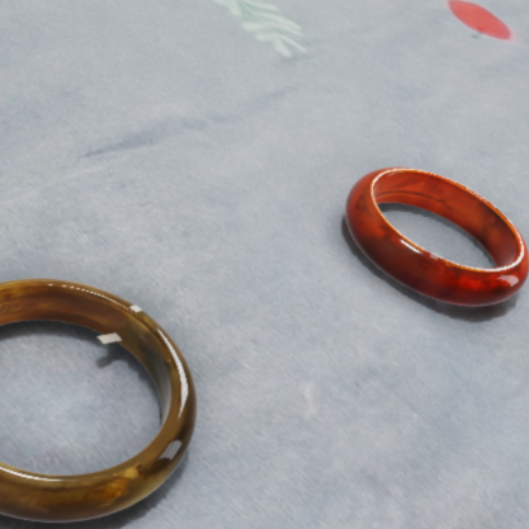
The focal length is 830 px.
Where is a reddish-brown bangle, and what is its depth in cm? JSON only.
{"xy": [415, 259], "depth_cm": 30.0}
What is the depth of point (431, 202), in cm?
35.6
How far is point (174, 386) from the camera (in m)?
0.22
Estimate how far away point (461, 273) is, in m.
0.30
